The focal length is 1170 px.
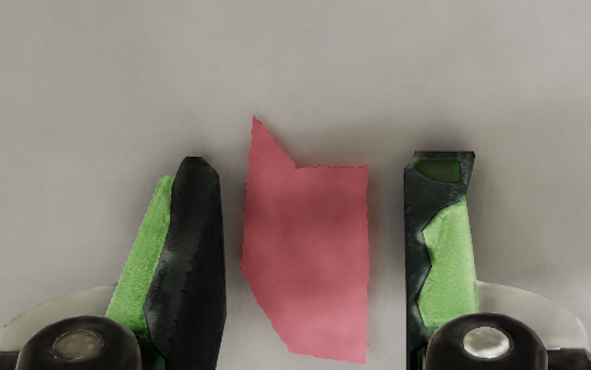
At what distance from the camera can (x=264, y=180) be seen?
15.9cm

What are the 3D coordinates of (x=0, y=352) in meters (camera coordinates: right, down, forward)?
(-0.031, 0.018, 0.129)

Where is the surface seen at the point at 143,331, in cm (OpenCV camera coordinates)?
(-1.6, 1.5, 12.7)

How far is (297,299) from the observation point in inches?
6.61

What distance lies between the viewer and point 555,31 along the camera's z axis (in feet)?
0.48

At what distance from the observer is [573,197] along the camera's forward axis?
0.16 m

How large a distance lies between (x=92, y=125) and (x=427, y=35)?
4.6 centimetres

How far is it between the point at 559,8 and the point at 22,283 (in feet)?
0.28

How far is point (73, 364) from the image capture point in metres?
0.12

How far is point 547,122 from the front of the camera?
154mm

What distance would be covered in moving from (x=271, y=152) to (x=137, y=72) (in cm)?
2.0

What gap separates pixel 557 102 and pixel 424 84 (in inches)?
0.70

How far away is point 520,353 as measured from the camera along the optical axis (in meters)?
0.11

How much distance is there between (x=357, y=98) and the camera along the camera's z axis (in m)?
0.15
